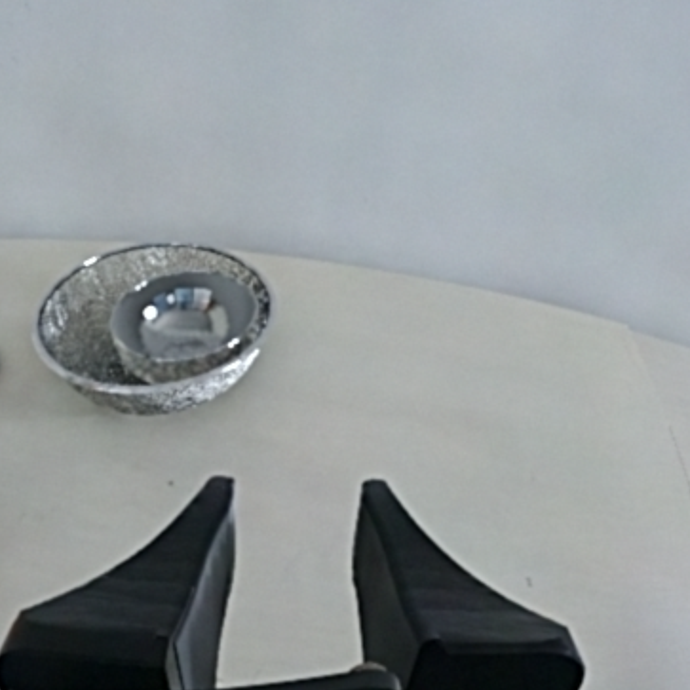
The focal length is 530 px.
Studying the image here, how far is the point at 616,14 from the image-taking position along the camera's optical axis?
16.93 inches

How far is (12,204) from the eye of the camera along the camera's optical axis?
2.061 feet

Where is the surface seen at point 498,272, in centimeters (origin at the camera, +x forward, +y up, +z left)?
(65.6, 9.6, -19.6)

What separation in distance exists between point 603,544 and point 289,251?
0.49 metres

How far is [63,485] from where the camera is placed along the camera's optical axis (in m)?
0.38

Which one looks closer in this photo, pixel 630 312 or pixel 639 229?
pixel 639 229

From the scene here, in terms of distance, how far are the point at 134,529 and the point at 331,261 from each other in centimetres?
42.1

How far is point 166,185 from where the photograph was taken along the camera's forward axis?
613 mm

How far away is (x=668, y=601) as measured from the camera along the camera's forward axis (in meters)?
0.36

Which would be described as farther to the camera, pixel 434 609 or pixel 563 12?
pixel 563 12

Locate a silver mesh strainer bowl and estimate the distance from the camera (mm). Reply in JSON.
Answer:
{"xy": [42, 333], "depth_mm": 410}

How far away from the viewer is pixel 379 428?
1.537 ft

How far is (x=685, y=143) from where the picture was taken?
0.50 m

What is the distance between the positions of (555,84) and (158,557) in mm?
583

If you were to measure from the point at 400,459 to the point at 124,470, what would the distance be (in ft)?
0.77

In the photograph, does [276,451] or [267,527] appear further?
[276,451]

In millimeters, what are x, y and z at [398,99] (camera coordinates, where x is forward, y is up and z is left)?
(530, 266, -59)

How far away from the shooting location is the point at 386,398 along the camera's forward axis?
1.636 ft
